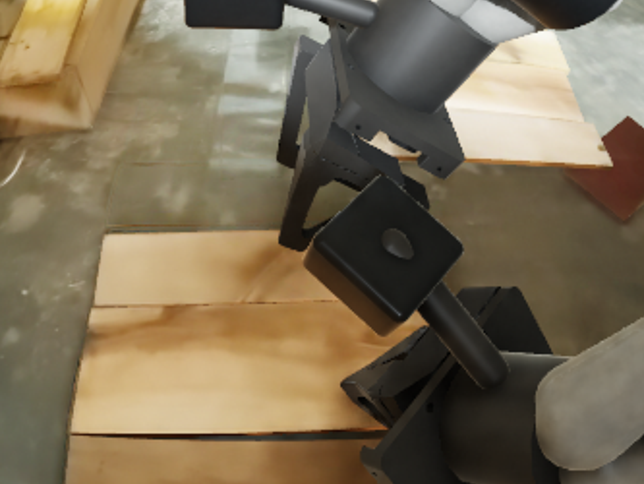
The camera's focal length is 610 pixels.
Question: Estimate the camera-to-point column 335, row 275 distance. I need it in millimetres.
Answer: ~203 mm

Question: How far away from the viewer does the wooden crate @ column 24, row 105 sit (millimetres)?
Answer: ~419 mm

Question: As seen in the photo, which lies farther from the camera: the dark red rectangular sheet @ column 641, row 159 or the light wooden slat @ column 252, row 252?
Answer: the dark red rectangular sheet

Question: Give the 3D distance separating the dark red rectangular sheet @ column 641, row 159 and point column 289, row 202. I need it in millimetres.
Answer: ~330 mm

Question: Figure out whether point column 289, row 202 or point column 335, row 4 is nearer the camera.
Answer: point column 335, row 4

